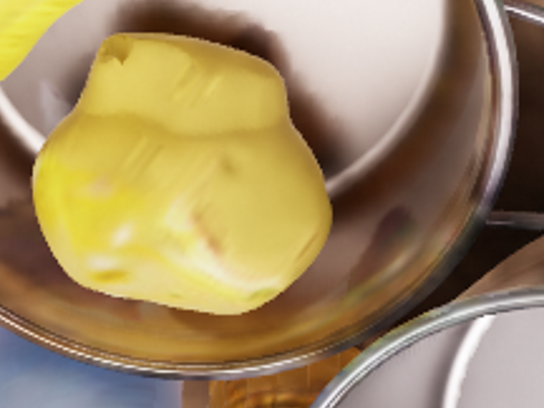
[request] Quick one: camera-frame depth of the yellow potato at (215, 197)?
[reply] 21.6 cm.
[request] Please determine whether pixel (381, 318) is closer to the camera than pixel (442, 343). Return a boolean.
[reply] True
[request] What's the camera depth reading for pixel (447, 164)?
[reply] 22.7 cm.
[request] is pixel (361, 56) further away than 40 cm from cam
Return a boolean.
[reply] False
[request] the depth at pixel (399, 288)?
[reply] 22.0 cm.
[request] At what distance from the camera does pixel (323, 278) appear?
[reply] 23.7 cm.
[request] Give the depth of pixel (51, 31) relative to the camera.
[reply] 23.6 cm.
